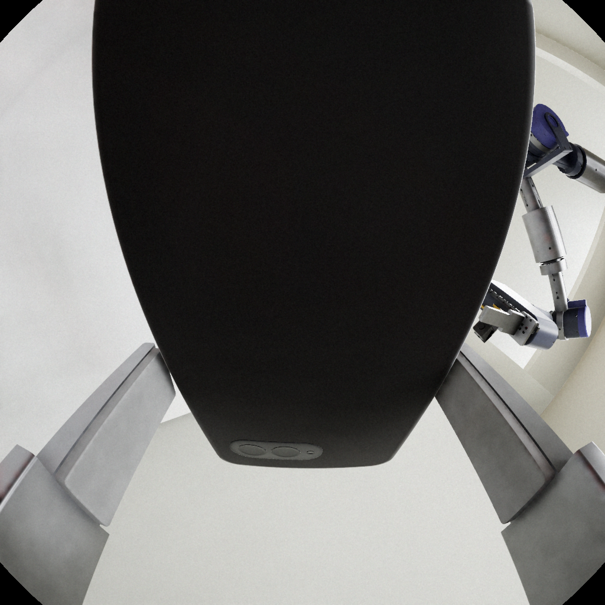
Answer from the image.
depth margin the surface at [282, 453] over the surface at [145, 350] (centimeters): 2.7
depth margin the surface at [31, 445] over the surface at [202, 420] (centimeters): 7.0
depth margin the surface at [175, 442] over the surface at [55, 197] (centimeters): 23.4
